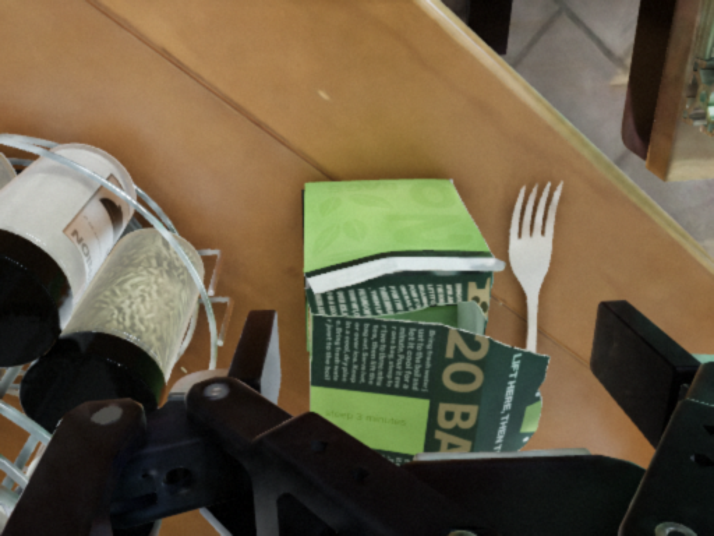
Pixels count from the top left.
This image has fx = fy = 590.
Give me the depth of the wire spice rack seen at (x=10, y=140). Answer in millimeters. 209 mm
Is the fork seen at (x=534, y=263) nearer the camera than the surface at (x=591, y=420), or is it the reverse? the fork seen at (x=534, y=263)
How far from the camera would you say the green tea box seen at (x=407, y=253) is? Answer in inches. 8 in
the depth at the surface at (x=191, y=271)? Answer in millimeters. 238 mm
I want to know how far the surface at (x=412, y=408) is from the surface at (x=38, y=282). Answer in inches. 5 in
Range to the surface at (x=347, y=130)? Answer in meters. 0.26 m
